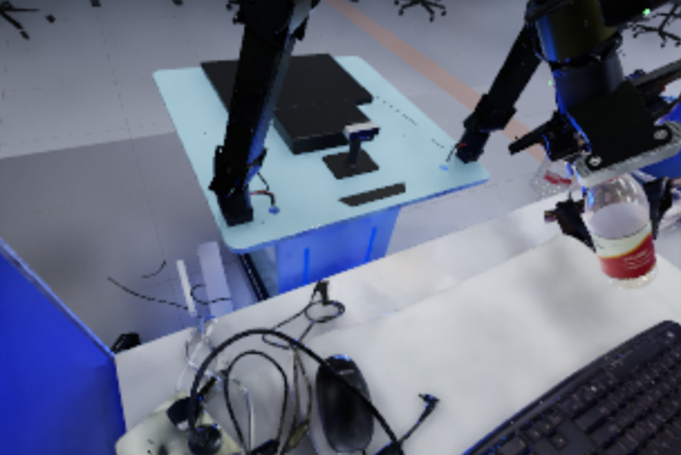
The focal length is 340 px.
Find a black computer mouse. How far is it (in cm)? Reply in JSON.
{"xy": [334, 413], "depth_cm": 37.2}
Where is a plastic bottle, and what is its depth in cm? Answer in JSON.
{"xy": [619, 249], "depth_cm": 44.9}
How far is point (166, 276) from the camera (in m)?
1.411
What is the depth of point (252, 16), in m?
0.352
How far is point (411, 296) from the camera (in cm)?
59.3
